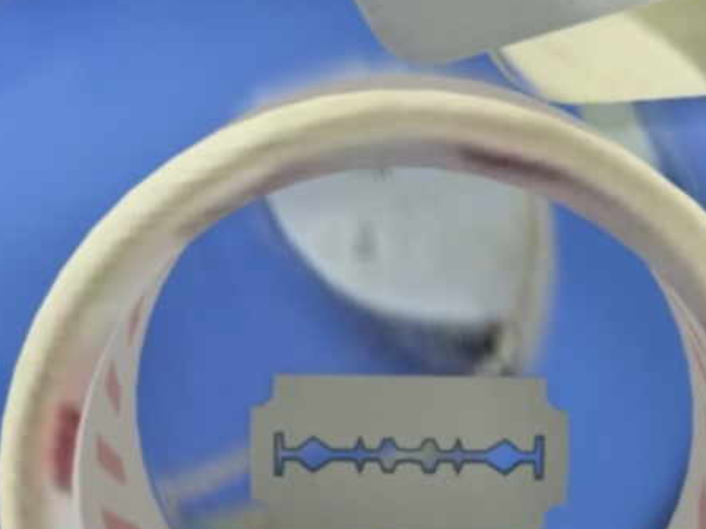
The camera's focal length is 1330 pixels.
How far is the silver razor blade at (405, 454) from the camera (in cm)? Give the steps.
Physical size ≈ 4.1 cm
Edge pixels: (250, 452), (568, 457)
Apparent size = √((568 − 250)² + (457 − 452)²) = 318 px
Depth = focal length × physical size ÷ apparent size = 1330 × 4.1 ÷ 318 = 17.1 cm
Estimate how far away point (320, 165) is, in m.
0.138
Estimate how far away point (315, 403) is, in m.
0.173
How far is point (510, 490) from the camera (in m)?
0.173
